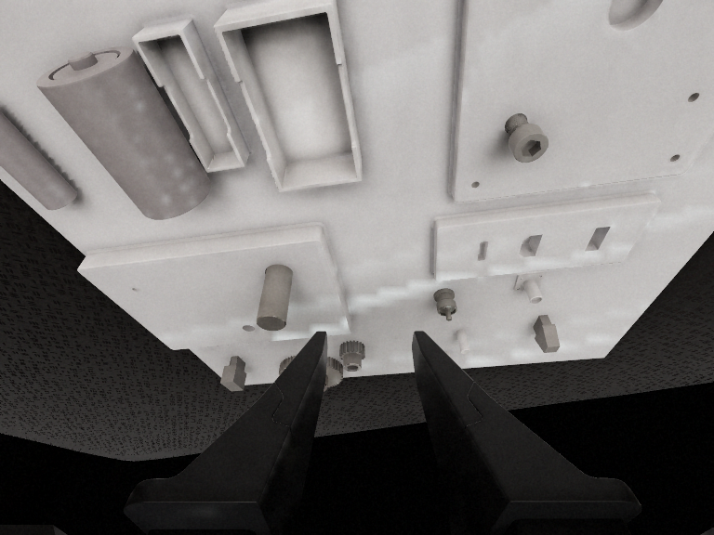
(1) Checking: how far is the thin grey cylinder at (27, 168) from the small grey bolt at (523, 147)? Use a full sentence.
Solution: The straight-line distance between the thin grey cylinder at (27, 168) and the small grey bolt at (523, 147) is 21.5cm.
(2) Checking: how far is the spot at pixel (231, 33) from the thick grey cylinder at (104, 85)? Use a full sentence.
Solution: The straight-line distance between the spot at pixel (231, 33) and the thick grey cylinder at (104, 85) is 4.5cm.
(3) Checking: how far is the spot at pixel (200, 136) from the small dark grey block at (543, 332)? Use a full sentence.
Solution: The straight-line distance between the spot at pixel (200, 136) and the small dark grey block at (543, 332) is 26.6cm.
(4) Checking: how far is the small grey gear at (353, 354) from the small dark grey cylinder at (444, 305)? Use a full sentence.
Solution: The straight-line distance between the small grey gear at (353, 354) and the small dark grey cylinder at (444, 305) is 10.0cm.
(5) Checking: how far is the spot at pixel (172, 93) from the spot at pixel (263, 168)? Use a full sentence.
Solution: The straight-line distance between the spot at pixel (172, 93) and the spot at pixel (263, 168) is 4.8cm.
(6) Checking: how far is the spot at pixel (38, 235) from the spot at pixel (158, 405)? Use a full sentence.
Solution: The straight-line distance between the spot at pixel (38, 235) and the spot at pixel (158, 405) is 30.1cm.
